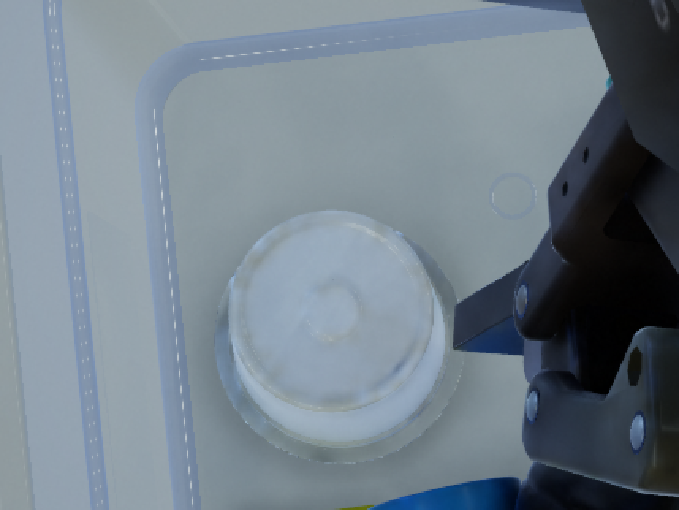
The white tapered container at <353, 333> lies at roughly 82 cm from the camera.
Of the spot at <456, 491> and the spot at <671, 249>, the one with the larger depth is the spot at <456, 491>.
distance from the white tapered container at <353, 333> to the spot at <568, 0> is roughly 11 cm
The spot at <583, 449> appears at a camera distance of 66 cm.
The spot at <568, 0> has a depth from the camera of 74 cm.
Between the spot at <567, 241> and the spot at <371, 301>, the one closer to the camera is the spot at <567, 241>.
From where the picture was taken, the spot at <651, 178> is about 65 cm away.
